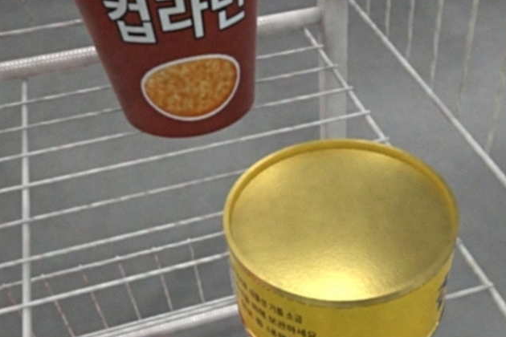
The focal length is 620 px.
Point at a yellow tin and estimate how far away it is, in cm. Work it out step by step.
Position in the image: (352, 258)
Endpoints: (230, 259), (452, 259)
Span in the image = 452 - 230 = 222 px
True span: about 6.5 cm
Distance from the camera = focal length * true span / span in the image = 620 * 6.5 / 222 = 18.2 cm
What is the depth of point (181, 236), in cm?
70.2
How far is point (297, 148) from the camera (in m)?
0.22
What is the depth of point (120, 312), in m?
0.63
